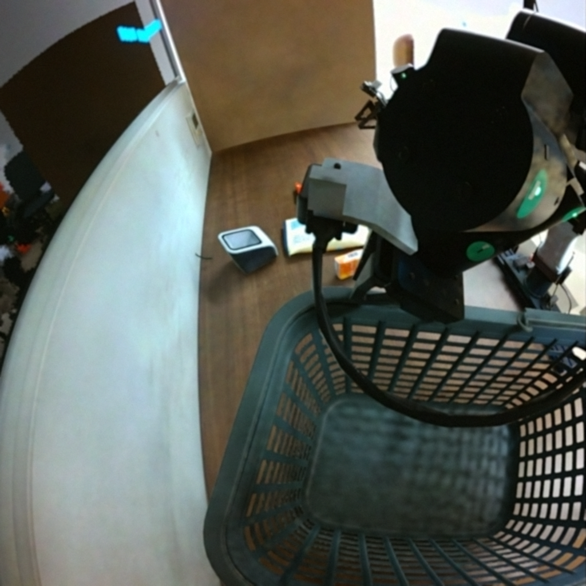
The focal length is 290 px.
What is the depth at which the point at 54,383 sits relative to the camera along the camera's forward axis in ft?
0.65

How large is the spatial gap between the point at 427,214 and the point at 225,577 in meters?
0.27

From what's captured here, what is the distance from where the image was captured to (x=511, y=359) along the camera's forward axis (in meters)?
0.28

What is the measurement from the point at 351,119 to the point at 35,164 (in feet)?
4.13

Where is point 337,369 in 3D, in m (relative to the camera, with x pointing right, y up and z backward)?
(0.061, -0.106, -0.384)

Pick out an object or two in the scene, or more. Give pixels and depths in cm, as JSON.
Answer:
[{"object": "grey plastic basket", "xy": [423, 477], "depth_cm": 35.6}, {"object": "barcode scanner", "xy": [247, 243], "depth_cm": 69.1}]

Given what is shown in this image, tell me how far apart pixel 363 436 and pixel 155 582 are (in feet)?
1.23

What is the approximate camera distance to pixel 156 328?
43.7 centimetres

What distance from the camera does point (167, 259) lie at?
1.780ft

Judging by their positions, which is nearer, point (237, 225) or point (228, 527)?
point (228, 527)

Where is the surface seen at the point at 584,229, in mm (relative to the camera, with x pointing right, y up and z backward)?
(354, 77, -215)

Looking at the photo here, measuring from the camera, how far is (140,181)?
0.46m

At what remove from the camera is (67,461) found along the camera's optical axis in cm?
17.6

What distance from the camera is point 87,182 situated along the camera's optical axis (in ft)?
1.12

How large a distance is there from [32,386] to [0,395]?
0.116 feet

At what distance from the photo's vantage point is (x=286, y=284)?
0.66 meters

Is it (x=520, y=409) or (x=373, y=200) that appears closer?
(x=520, y=409)

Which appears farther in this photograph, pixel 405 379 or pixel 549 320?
pixel 405 379
